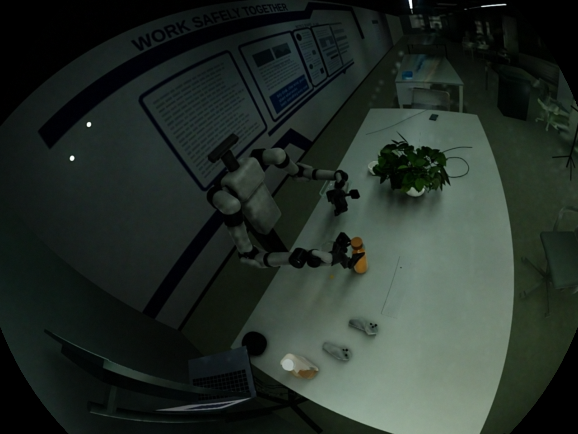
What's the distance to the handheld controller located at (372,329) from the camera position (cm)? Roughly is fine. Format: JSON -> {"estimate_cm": 71}
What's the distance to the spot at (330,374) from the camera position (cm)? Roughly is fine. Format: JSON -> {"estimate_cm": 68}
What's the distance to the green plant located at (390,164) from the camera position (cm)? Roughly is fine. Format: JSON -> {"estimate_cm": 104}
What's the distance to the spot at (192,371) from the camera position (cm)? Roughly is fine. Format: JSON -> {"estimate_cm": 73}
